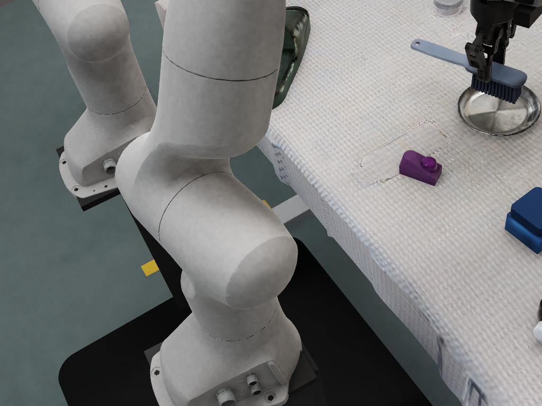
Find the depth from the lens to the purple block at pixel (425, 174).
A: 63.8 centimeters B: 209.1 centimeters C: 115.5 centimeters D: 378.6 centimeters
C
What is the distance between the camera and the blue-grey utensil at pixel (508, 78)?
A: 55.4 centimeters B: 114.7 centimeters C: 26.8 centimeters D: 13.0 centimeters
B
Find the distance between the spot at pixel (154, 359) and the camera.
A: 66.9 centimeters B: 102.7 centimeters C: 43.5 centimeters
B
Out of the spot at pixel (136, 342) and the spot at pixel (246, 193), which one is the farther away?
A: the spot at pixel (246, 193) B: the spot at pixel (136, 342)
B
